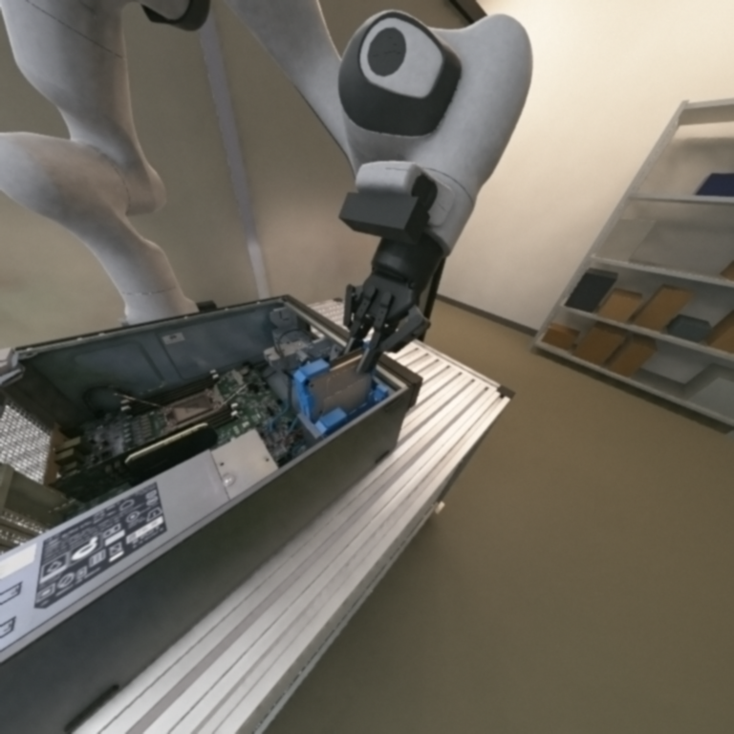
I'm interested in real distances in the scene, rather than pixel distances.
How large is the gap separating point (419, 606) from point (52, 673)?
1063 mm

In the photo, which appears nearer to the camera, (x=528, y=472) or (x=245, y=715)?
(x=245, y=715)

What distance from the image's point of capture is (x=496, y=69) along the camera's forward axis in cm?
18.8

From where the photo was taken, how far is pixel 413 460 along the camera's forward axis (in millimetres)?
420

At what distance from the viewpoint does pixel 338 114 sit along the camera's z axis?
0.979 ft

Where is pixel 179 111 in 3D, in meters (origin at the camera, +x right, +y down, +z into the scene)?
(-0.518, -0.705, 0.606)

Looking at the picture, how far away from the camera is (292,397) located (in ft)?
1.66

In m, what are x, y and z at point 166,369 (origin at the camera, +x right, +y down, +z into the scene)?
(-0.418, 0.005, 0.459)

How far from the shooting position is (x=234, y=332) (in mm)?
514

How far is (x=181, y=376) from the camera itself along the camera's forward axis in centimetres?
48.3

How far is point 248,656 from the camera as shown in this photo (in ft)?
0.76

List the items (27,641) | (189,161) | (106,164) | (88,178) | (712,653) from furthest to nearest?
1. (712,653)
2. (189,161)
3. (106,164)
4. (88,178)
5. (27,641)

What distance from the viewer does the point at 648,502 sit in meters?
1.21

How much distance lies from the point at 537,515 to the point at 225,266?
6.024ft

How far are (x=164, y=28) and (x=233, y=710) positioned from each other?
4.083 feet

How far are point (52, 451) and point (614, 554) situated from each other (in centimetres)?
188.9

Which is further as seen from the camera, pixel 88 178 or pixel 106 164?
pixel 106 164
